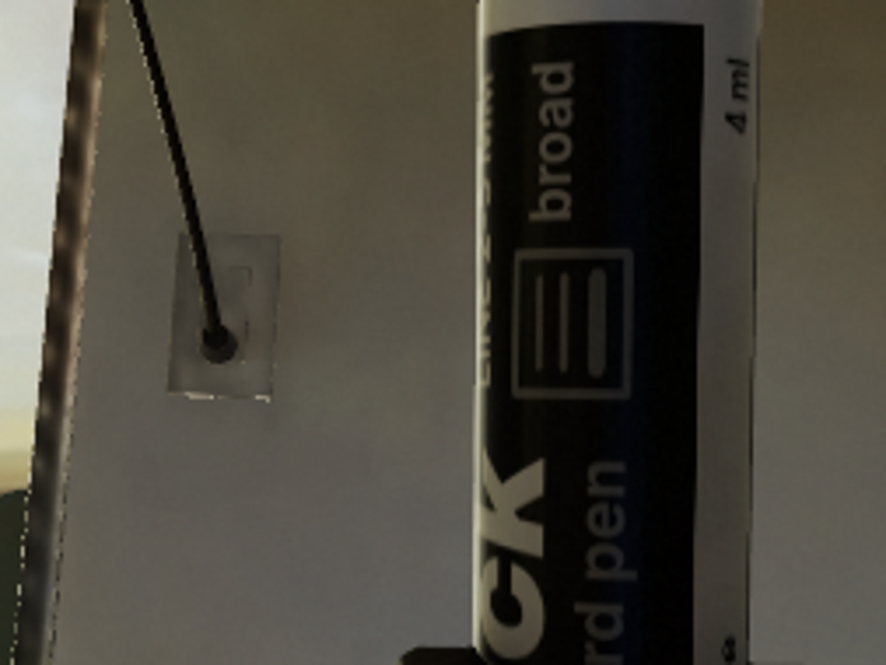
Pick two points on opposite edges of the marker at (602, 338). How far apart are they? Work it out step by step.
True size ≈ 1.8 cm
Opposite edges: (476, 337), (756, 340)
Apparent size = √((756 − 476)² + (340 − 337)²) = 280 px
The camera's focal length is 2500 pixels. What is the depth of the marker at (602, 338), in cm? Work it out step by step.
Depth = focal length × true size ÷ apparent size = 2500 × 1.8 ÷ 280 = 16.1 cm
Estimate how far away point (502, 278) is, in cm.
16.1
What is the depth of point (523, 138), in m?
0.160
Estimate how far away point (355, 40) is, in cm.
175.7
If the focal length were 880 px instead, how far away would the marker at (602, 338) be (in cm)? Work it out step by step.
Depth = focal length × true size ÷ apparent size = 880 × 1.8 ÷ 280 = 5.7 cm
